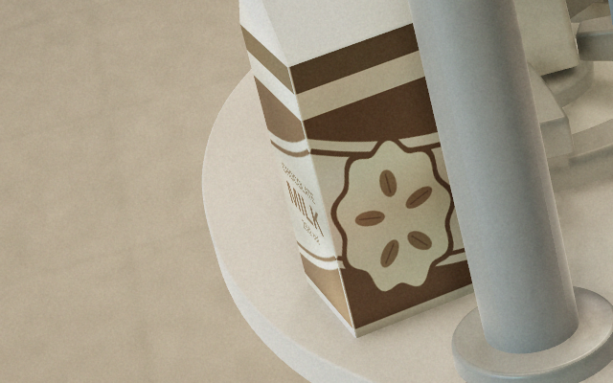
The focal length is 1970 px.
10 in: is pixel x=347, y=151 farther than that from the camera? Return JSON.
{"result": true}
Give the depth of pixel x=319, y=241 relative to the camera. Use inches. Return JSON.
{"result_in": 19.6}
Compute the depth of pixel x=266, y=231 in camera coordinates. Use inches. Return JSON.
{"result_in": 22.0}
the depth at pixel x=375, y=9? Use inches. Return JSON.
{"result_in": 18.5}
